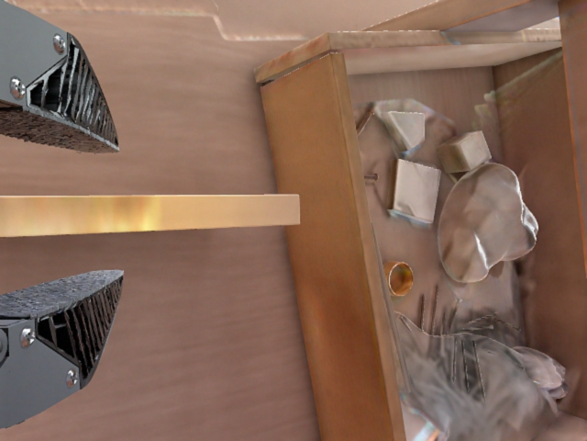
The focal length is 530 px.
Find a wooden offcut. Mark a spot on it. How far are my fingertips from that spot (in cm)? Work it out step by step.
Where the fingertips would meet: at (112, 211), depth ≈ 20.1 cm
Wooden offcut: at (128, 212), depth ≈ 22.3 cm
Ahead = object depth − fingertip depth = 22.3 − 20.1 = 2.2 cm
Right of the fingertips ≈ 0.0 cm
Down from the fingertips ≈ 0.0 cm
Total distance = √(ahead² + right² + down²) = √(2.2² + 0.0² + 0.0²) = 2.2 cm
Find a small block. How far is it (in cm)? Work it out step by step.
Position in the image: (450, 153)
Edges: (441, 161), (486, 143)
Apparent span = √((486 − 441)² + (161 − 143)²) = 48 px
Physical span ≈ 4.2 cm
Depth = focal length × physical span / apparent span = 530 × 4.2 / 48 = 46.4 cm
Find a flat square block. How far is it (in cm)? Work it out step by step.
Position in the image: (418, 202)
Edges: (408, 217), (416, 163)
Apparent span = √((416 − 408)² + (217 − 163)²) = 55 px
Physical span ≈ 4.6 cm
Depth = focal length × physical span / apparent span = 530 × 4.6 / 55 = 44.3 cm
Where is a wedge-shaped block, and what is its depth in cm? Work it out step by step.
Position in the image: (412, 127)
Edges: (402, 112), (402, 151)
Apparent span = 151 − 112 = 39 px
Physical span ≈ 3.2 cm
Depth = focal length × physical span / apparent span = 530 × 3.2 / 39 = 43.5 cm
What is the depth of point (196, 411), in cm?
35.8
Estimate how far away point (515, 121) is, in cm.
49.9
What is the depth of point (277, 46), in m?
0.39
